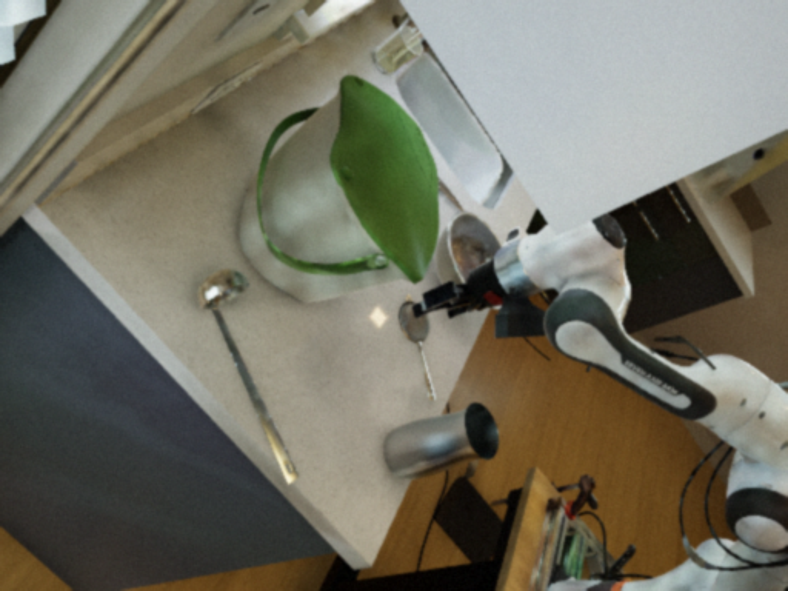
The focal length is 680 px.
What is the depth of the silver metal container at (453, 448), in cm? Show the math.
True size ≈ 17.2 cm
Edges: (385, 457), (497, 426)
Size in pixels = sqrt((497 - 385)^2 + (457 - 426)^2) = 116 px
Depth = focal length * true size / size in pixels = 680 * 17.2 / 116 = 100.8 cm
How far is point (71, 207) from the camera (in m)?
0.801
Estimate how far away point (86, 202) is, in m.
0.818
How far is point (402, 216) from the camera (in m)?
0.885
